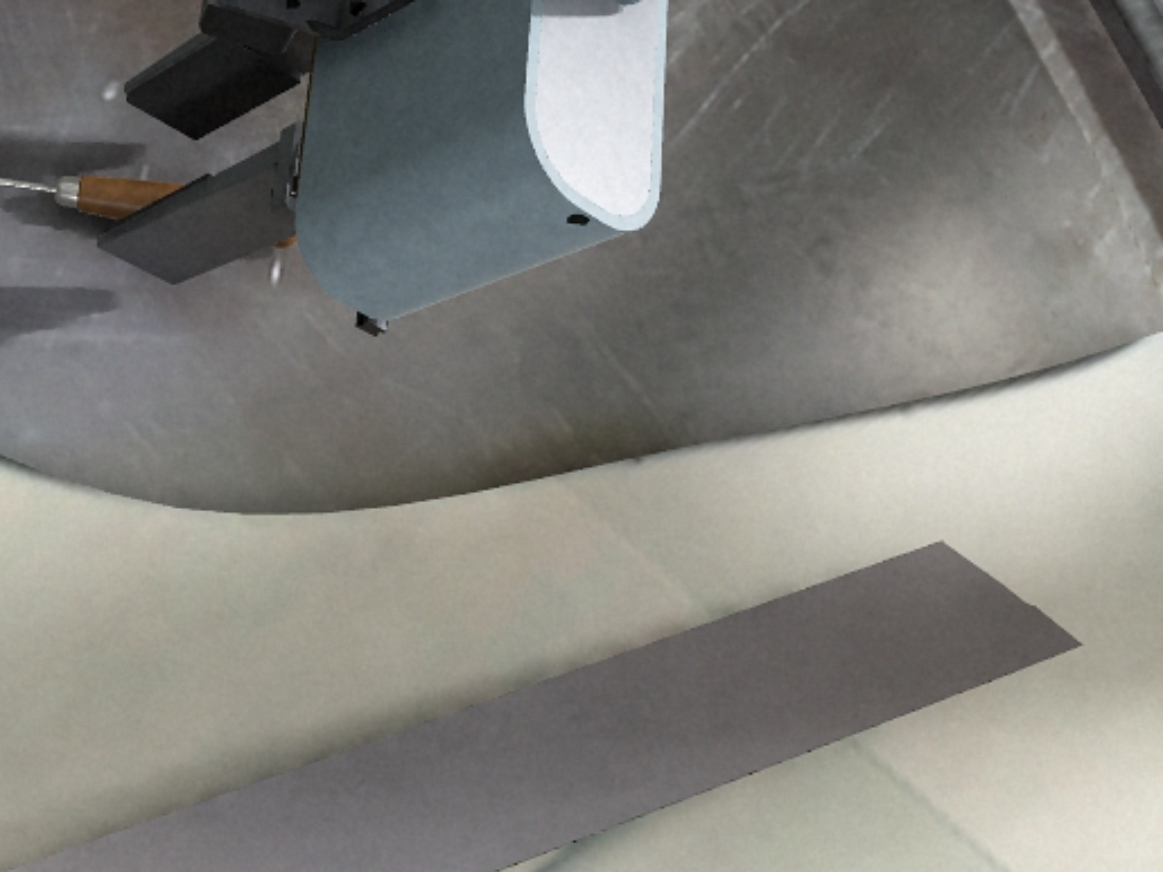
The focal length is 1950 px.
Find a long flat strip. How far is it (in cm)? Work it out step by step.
Location: (802, 701)
Opposite edges: (475, 704), (530, 859)
Size in the image = sqrt((530 - 475)^2 + (859 - 704)^2) = 164 px
Physical size: about 4.7 cm
Distance from the camera = focal length * physical size / size in the image = 1950 * 4.7 / 164 = 55.9 cm
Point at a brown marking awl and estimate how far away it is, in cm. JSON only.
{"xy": [111, 204], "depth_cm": 60.7}
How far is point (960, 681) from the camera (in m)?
0.60
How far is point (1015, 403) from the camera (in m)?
0.64
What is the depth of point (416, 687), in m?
0.57
